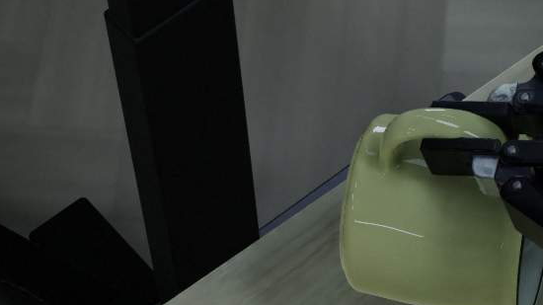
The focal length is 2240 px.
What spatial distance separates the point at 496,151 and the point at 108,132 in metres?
1.080

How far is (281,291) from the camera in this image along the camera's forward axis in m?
1.114

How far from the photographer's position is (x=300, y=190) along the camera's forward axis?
1.974m

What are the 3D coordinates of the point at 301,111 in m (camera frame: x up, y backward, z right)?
(0.037, -2.022, 0.027)

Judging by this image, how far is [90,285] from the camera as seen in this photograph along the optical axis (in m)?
1.890

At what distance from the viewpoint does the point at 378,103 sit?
6.631ft

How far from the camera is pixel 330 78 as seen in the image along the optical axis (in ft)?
6.692

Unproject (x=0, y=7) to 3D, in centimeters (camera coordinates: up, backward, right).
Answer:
(13.7, -210.9, -25.6)

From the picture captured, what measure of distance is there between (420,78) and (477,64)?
2.13 inches

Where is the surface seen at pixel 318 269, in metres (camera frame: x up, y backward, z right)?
(-0.059, -1.120, 0.023)

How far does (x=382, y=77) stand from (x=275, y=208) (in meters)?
0.169

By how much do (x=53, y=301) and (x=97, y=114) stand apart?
0.220m

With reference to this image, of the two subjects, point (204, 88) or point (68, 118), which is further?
point (68, 118)

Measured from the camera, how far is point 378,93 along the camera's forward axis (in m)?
2.027

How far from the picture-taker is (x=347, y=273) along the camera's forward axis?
40.76 inches

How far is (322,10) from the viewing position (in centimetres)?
208.4

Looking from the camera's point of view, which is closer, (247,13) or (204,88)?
(204,88)

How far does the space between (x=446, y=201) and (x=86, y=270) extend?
0.930m

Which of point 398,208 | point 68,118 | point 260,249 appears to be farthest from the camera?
point 68,118

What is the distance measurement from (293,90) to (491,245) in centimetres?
104.2

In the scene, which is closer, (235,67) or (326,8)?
(235,67)

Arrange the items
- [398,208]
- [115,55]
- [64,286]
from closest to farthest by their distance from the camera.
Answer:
[398,208] → [115,55] → [64,286]

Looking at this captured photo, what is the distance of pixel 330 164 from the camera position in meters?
1.987
